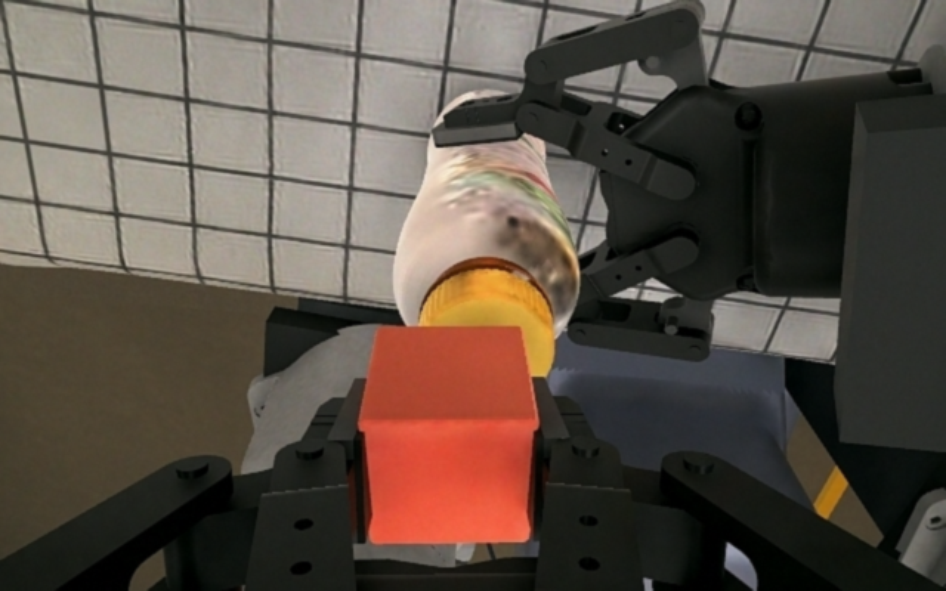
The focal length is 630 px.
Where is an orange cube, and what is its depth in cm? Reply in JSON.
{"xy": [438, 451], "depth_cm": 12.5}
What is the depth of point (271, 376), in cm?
42.6
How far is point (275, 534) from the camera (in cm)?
8.0
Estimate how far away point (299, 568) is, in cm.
7.4
